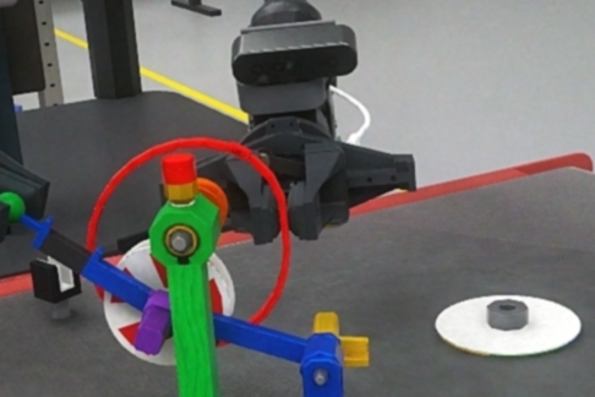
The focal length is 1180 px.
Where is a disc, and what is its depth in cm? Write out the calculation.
Pixel: (470, 328)
Opposite edges: (435, 325), (580, 325)
Apparent size = 580 − 435 = 145 px
True size ≈ 10.3 cm
Depth = focal length × true size ÷ apparent size = 1180 × 10.3 ÷ 145 = 83.8 cm
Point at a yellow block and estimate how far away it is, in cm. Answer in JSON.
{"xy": [348, 343], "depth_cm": 66.7}
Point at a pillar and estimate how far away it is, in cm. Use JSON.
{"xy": [190, 291], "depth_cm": 60.9}
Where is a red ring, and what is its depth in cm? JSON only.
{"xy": [131, 166], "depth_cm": 67.7}
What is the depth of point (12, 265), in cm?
113.6
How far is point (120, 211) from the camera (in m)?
1.271
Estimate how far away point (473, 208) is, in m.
1.118
